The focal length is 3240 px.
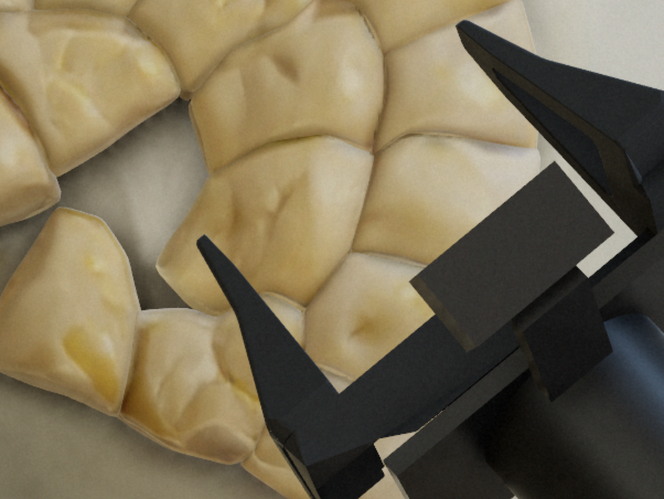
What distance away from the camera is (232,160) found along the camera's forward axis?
949 millimetres

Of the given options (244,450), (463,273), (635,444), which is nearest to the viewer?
(463,273)

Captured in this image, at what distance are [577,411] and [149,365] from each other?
0.17m

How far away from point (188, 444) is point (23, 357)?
55 millimetres

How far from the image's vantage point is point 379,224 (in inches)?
37.18

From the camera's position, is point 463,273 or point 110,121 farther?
point 110,121

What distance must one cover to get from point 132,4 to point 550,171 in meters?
0.23

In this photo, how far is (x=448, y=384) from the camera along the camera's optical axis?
0.82 meters

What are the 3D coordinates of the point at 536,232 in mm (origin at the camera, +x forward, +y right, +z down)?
(757, 48, -4)

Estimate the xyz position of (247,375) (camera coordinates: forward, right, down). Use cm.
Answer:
(93.8, -2.4, 3.7)

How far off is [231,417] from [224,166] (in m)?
0.07

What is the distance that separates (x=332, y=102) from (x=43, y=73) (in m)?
0.09

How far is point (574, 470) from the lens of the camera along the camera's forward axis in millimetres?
813

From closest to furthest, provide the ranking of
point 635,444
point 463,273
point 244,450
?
point 463,273 < point 635,444 < point 244,450

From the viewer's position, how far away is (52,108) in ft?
3.10

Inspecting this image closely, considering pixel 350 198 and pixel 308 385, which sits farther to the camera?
pixel 350 198

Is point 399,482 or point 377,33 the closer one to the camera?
point 399,482

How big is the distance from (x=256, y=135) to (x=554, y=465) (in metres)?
0.17

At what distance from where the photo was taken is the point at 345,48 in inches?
37.33

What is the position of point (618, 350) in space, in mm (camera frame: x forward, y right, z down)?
(822, 73, 26)

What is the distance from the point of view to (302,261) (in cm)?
94.3

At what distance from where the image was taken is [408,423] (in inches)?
32.35

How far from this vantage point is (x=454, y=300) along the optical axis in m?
0.76
